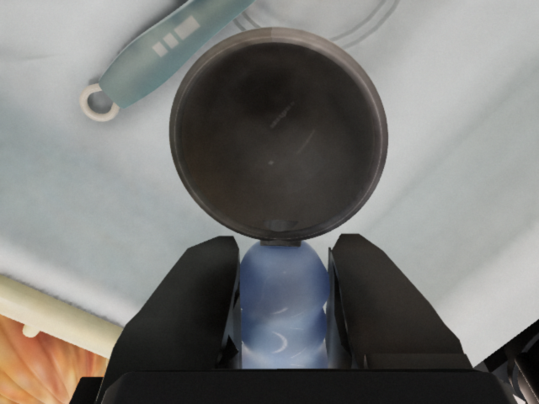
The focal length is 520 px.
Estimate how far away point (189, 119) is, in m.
0.093
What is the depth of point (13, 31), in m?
0.162
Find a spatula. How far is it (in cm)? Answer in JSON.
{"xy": [165, 60], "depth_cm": 15.9}
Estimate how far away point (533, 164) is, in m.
0.157
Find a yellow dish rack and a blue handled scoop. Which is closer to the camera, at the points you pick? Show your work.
Yellow dish rack: at (50, 312), depth ≈ 13.7 cm
Blue handled scoop: at (310, 121), depth ≈ 10.3 cm
Comparison: 10.3 < 13.7
Answer: blue handled scoop
